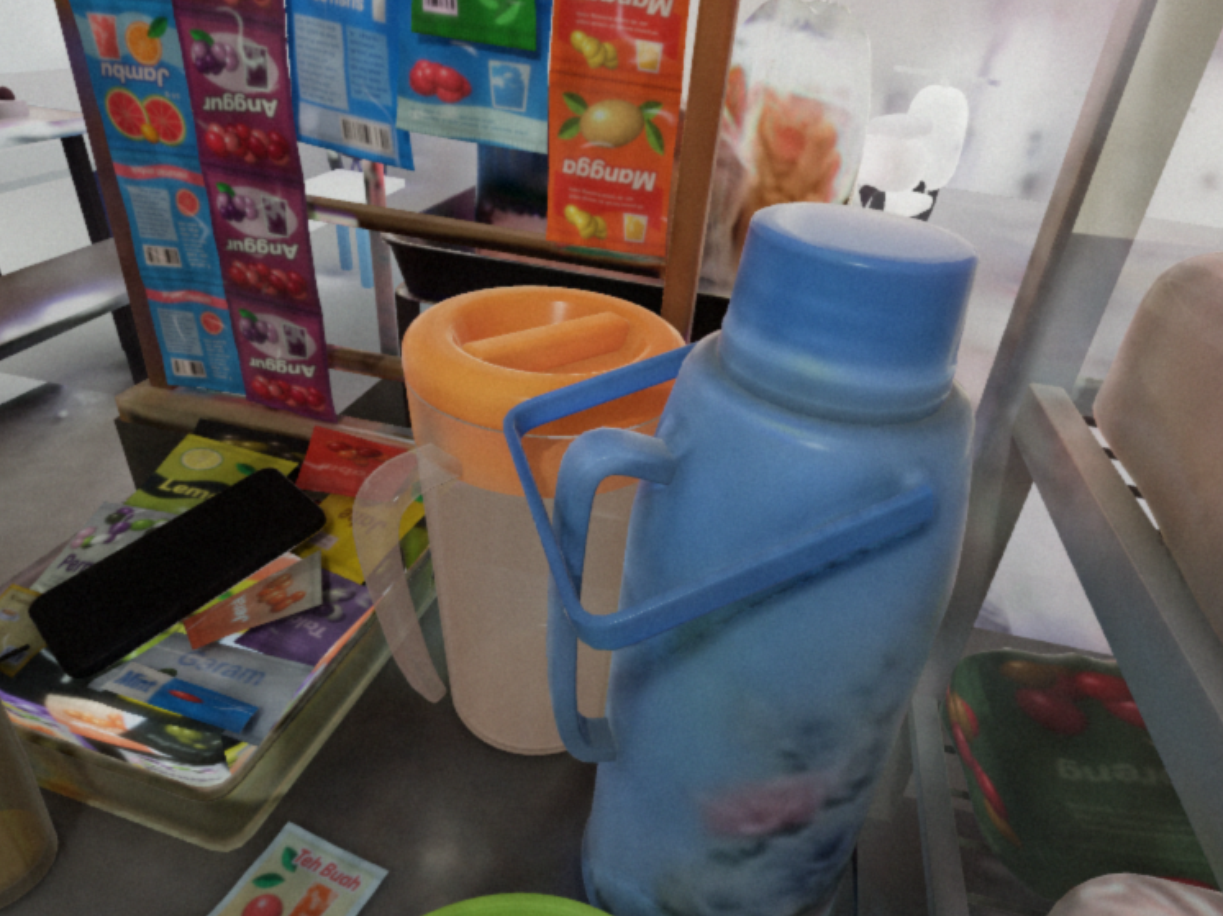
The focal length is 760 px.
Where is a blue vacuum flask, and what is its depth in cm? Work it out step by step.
Pixel: (735, 770)
Edges: (549, 695), (939, 627)
Size in the image = √((939 - 549)² + (695 - 627)²) = 396 px
True size ≈ 15.1 cm
Depth = focal length × true size / size in the image = 760 × 15.1 / 396 = 29.0 cm
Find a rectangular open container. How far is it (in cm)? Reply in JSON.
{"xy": [220, 825], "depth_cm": 40.8}
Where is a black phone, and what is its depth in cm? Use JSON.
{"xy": [153, 564], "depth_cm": 48.6}
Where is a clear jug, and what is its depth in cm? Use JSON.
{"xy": [482, 600], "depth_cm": 40.6}
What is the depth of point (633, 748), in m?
0.318
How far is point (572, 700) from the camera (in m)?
0.307
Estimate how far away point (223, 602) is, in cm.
47.3
